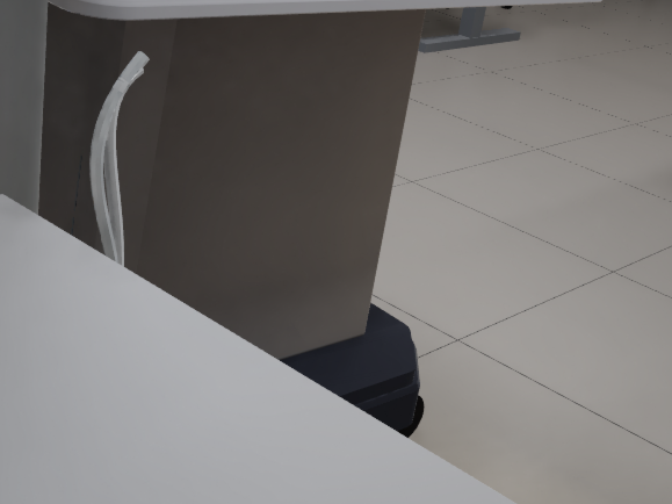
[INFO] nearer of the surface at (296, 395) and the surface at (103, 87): The surface at (296, 395).
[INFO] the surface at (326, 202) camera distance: 1.61 meters.
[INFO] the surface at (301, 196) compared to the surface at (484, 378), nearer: The surface at (301, 196).
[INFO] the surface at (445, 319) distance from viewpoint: 2.26 meters.
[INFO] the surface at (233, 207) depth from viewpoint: 1.49 meters.
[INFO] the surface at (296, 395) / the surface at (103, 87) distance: 0.85 meters.
